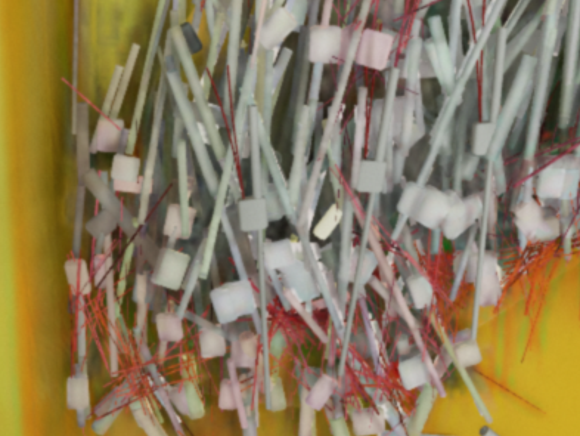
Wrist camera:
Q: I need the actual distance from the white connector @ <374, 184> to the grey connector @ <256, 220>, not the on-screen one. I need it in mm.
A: 27 mm
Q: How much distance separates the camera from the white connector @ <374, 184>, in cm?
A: 19.8 cm
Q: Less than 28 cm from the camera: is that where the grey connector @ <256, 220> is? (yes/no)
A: yes
